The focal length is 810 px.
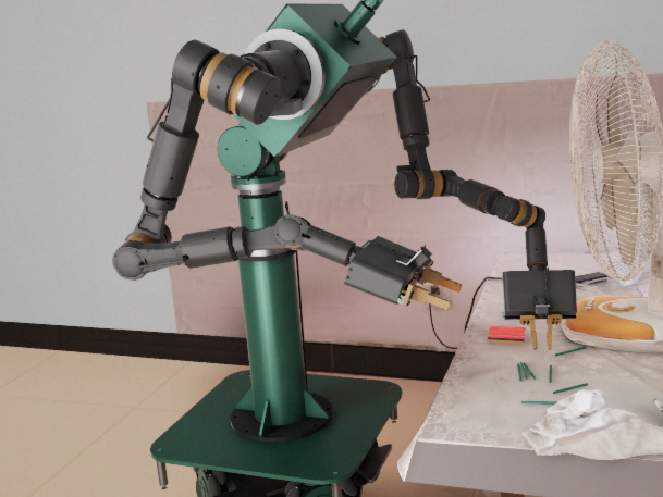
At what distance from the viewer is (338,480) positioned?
1671 millimetres

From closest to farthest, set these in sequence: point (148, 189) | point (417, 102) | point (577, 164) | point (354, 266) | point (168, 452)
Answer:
point (354, 266)
point (148, 189)
point (577, 164)
point (168, 452)
point (417, 102)

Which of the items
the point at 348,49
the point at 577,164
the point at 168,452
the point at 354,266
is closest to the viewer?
the point at 354,266

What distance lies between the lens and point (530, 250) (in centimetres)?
168.6

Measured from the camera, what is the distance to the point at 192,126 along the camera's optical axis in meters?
1.39

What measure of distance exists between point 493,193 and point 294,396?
655 millimetres

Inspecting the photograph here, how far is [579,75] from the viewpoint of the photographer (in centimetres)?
167.9

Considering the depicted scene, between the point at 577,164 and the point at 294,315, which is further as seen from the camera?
the point at 294,315

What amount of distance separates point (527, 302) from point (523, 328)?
0.548ft

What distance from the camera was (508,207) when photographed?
66.00 inches

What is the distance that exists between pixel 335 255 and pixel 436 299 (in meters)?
0.18

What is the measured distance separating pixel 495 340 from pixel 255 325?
0.54 meters

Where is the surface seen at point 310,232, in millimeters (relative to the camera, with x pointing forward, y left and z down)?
(1306, 34, -26)

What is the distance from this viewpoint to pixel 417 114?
194.9cm

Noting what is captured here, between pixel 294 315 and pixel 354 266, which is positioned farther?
pixel 294 315

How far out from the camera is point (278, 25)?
1.53 m

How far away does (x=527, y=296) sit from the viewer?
5.384 feet

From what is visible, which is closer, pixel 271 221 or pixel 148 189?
pixel 148 189

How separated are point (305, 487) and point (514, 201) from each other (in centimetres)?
78.1

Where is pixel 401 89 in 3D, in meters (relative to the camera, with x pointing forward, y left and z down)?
(1.964, -0.169, -0.386)

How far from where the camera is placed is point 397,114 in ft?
6.47

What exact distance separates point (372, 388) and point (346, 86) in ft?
2.75

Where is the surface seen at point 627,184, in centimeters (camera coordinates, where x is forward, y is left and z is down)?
(163.3, -59.4, -12.9)
